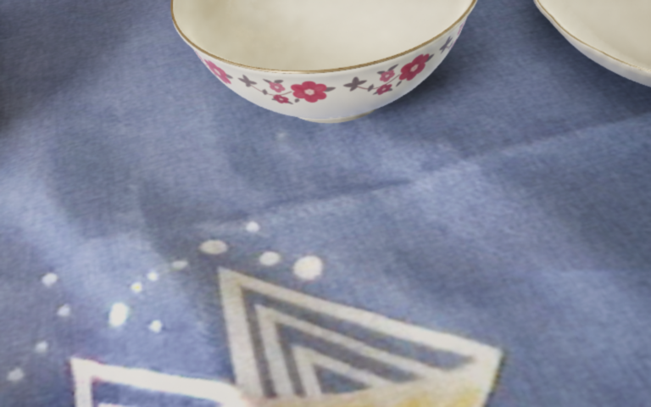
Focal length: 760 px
- what is distance of pixel (357, 56) to the camera
A. 9.9 inches
B. 4.6 inches
- A
- Find the depth of pixel (323, 117).
A. 1.6 inches
B. 2.8 inches
C. 8.6 inches
D. 4.9 inches
- C
- Give me the depth of pixel (576, 8).
A. 4.7 inches
B. 10.0 inches
- B
- From the camera's point of view, is pixel (267, 17) or pixel (281, 97) farther away?
A. pixel (281, 97)
B. pixel (267, 17)
- B
- the depth at pixel (181, 11)?
A. 8.9 inches
B. 13.9 inches
- A
- From the camera, how far is pixel (248, 1)?
A. 15.9 inches
B. 10.0 inches
- B
